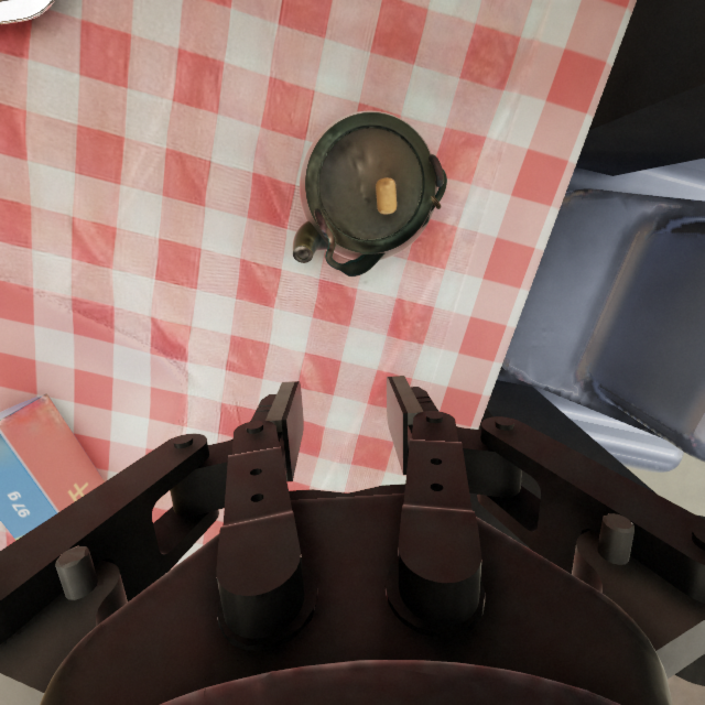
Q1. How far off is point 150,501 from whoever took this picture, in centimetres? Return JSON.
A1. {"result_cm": 8.8}

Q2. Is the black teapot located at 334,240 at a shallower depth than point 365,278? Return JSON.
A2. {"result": true}

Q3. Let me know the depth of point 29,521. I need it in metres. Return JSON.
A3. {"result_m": 0.300}

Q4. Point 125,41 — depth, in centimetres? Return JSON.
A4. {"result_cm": 25.0}

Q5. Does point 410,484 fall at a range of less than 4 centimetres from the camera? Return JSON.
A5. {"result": false}

